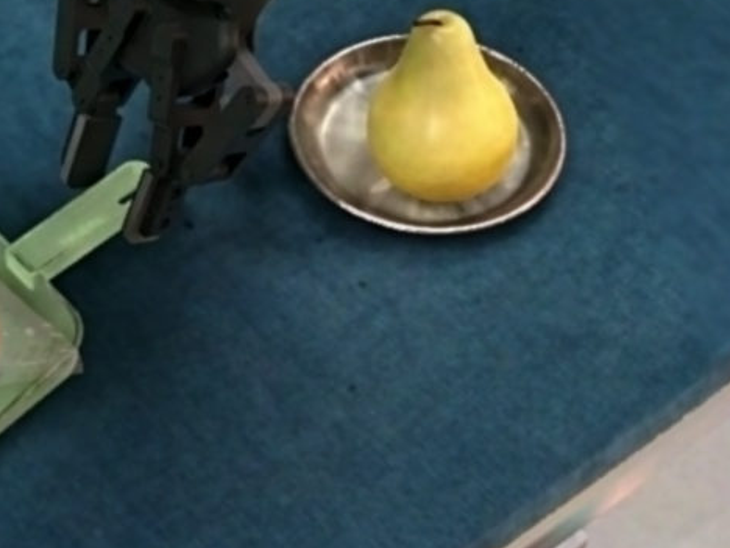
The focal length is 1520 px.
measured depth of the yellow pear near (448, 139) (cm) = 70.9
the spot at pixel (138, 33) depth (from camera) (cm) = 66.2
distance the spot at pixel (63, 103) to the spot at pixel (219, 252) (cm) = 13.1
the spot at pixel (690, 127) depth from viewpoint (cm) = 79.6
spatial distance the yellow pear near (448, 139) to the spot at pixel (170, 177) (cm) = 13.2
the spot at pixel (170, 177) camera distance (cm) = 66.8
